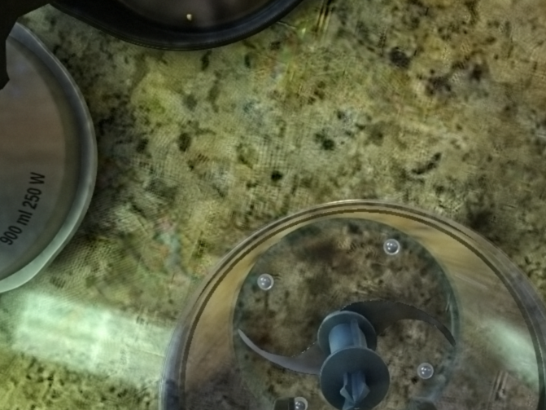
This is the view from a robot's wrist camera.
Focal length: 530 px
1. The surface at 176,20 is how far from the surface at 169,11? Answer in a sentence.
It's about 6 mm.
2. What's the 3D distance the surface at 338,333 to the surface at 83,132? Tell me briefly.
Just about 150 mm.
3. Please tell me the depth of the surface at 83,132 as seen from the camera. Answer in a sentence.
I'd say 256 mm.
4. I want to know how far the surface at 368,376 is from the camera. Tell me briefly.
206 mm from the camera.
